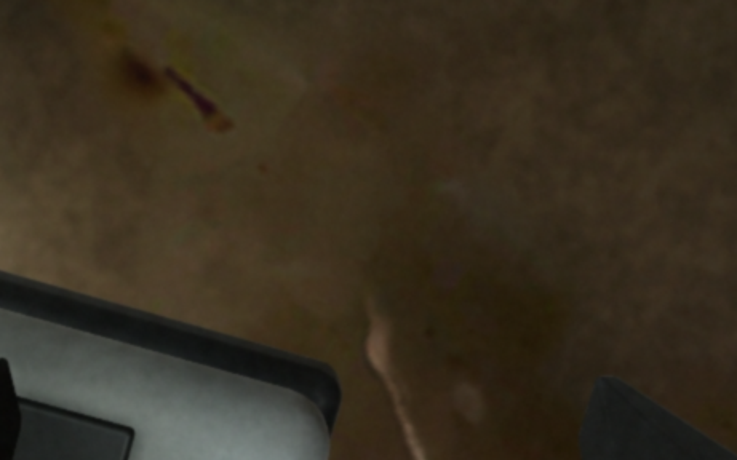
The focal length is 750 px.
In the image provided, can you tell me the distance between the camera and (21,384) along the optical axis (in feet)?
1.622

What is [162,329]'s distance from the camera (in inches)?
23.48

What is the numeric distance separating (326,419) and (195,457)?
0.424ft

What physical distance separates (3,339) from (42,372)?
0.124 feet

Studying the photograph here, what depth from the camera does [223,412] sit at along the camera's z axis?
0.516m

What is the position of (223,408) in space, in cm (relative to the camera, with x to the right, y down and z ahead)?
(-10.2, 12.5, 51.8)

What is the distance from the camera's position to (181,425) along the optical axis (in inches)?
19.94

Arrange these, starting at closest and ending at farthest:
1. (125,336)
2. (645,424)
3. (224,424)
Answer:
(645,424)
(224,424)
(125,336)

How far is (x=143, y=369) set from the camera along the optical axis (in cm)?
52.1

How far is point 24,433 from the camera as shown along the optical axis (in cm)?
48.9

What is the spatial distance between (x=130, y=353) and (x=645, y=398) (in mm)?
480

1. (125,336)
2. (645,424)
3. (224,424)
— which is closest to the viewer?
(645,424)

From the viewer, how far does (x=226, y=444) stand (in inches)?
20.06

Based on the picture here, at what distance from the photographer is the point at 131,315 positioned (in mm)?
602

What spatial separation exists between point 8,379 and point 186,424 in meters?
0.419

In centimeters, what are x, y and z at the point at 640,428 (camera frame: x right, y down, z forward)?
(3.6, 2.6, 10.1)

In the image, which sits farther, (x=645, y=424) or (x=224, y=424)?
(x=224, y=424)

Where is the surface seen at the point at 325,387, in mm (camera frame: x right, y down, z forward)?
(-35, 127, 604)

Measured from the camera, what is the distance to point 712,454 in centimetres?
9.0

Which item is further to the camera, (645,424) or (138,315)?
(138,315)

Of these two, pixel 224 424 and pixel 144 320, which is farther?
pixel 144 320

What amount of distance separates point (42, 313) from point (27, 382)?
0.092 meters

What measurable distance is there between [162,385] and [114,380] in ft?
0.108
